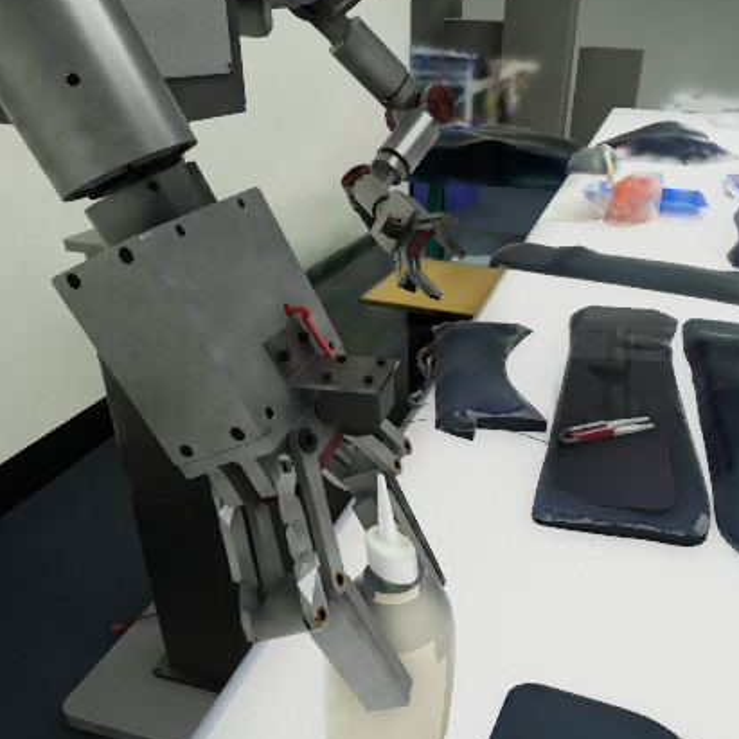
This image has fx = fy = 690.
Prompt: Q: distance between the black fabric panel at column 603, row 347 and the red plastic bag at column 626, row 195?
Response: 84.3 centimetres

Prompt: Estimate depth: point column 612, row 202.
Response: 159.4 centimetres

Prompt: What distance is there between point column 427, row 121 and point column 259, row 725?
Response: 110.5 centimetres

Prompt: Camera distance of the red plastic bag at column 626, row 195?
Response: 155.9 centimetres

